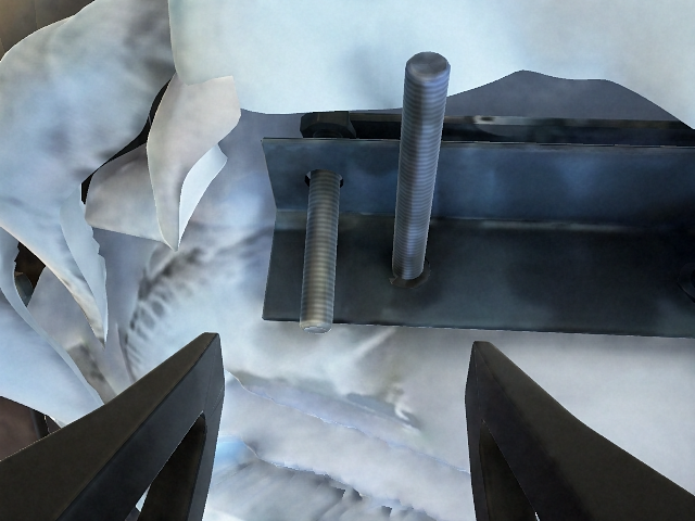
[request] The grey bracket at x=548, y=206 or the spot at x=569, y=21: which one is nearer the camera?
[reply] spot at x=569, y=21
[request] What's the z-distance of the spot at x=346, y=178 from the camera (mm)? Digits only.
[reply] 158
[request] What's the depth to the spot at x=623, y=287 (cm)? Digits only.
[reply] 16.1
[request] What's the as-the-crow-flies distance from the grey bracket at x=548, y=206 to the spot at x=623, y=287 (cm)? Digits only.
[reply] 2.8
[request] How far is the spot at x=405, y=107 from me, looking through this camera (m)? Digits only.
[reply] 0.119
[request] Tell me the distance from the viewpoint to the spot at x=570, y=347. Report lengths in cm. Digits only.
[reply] 16.3
